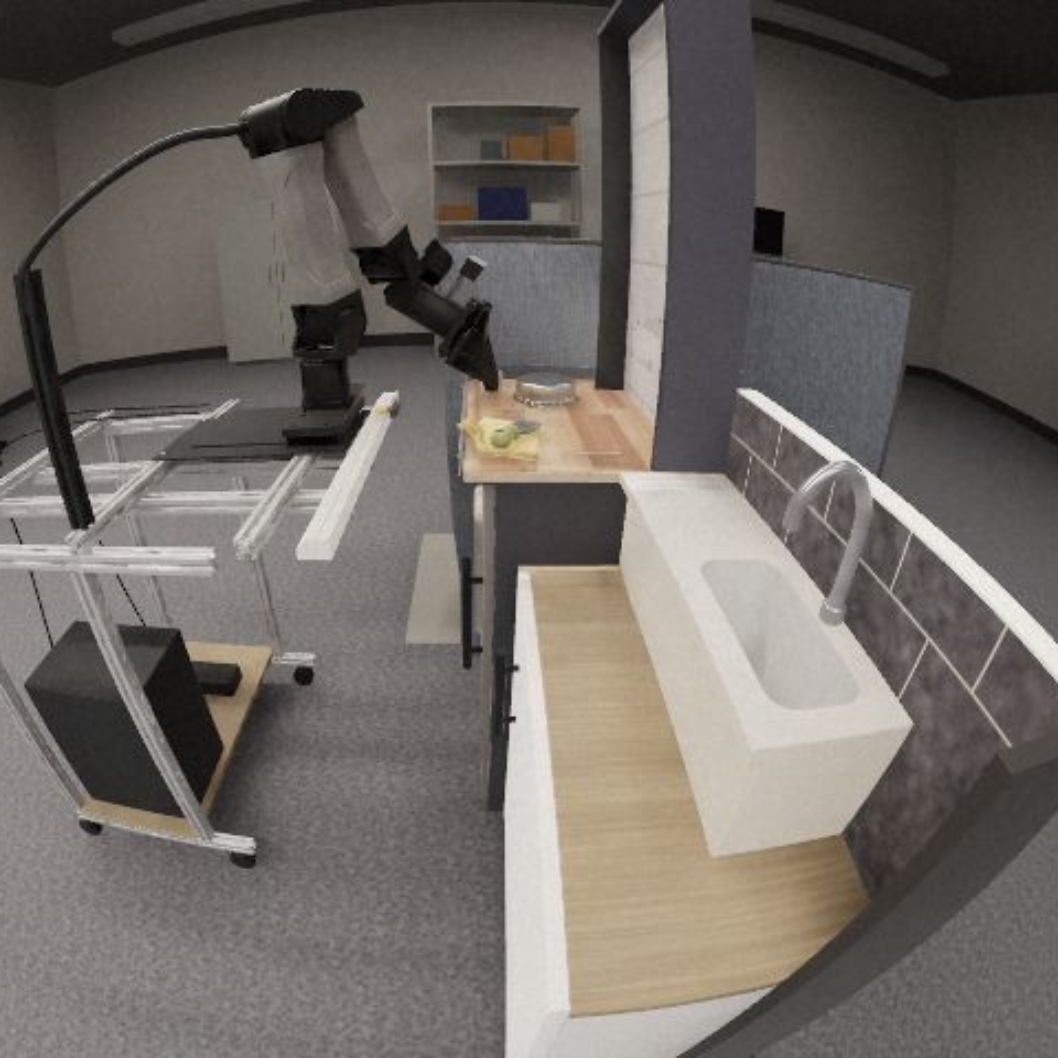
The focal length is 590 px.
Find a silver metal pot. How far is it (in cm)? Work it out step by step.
Location: (556, 393)
Opposite edges: (516, 390), (574, 390)
Size in the image = 574 - 516 = 58 px
Physical size ~ 8.3 cm
Distance from the camera = focal length * physical size / size in the image = 590 * 8.3 / 58 = 84.4 cm
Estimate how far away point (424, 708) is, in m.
1.109
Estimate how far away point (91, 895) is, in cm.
69.4
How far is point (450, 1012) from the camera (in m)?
0.585
